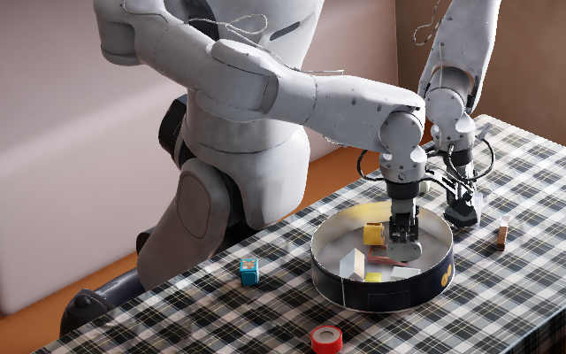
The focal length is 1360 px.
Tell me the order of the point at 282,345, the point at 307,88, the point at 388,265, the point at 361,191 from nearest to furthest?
the point at 307,88 < the point at 282,345 < the point at 388,265 < the point at 361,191

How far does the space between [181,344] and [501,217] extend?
67.7 centimetres

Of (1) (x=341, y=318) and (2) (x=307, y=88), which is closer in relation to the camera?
(2) (x=307, y=88)

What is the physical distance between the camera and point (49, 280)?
3754 millimetres

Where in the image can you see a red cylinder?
(329, 342)

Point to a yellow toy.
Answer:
(370, 237)

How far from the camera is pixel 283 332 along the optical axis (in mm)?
2340

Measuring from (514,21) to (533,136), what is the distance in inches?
48.84

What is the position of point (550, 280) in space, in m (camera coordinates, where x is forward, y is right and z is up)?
(2.405, 0.472, -0.183)

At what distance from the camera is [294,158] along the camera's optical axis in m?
2.643

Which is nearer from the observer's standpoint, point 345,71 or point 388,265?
point 388,265

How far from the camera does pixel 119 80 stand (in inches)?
151.83

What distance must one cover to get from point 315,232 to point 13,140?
1.377 meters

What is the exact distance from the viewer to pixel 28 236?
3.655 m

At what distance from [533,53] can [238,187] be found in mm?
1631

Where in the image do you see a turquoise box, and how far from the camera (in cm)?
[247, 274], 245.1 cm

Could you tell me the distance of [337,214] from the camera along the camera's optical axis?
253.3cm

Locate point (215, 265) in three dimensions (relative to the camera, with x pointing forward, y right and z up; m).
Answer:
(2.532, -0.126, -0.163)

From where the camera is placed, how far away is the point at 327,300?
2409mm

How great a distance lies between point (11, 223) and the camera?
360.1 cm
